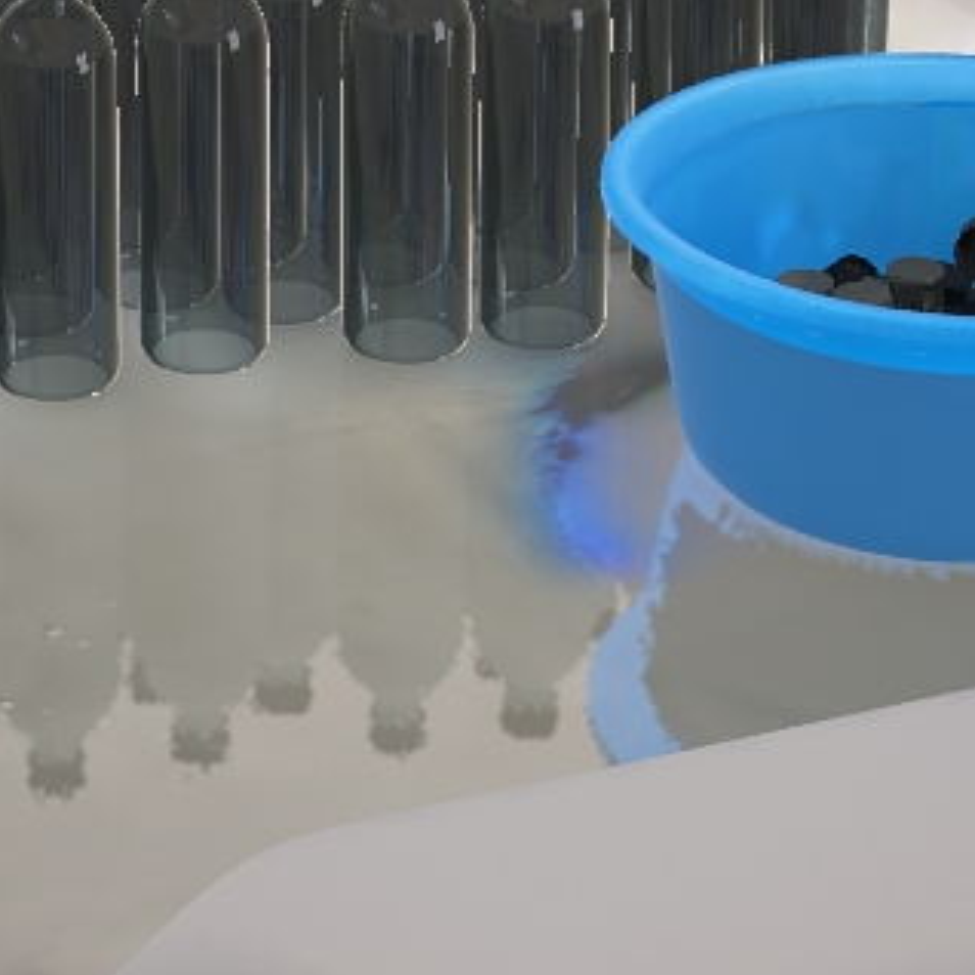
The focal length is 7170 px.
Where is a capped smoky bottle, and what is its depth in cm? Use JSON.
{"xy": [225, 274], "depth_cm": 341.9}
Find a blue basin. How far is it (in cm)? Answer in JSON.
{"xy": [826, 433], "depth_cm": 324.7}
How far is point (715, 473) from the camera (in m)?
3.32
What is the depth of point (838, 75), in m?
3.46
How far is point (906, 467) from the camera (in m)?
3.24
